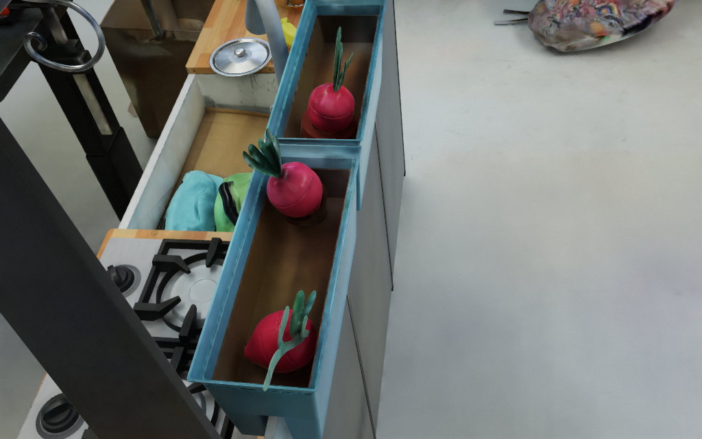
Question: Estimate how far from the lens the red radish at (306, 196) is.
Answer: Roughly 63 centimeters from the viewpoint.

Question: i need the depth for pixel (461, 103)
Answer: Estimated at 183 centimeters.

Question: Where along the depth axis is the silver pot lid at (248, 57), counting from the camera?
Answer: The depth is 106 centimeters.

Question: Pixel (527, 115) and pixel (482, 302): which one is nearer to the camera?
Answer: Looks like pixel (482, 302).

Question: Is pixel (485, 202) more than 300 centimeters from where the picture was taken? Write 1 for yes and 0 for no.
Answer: 0

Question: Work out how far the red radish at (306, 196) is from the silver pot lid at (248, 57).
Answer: About 50 centimeters, straight-line.

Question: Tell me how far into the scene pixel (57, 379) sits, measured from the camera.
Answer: Looks like 38 centimeters.

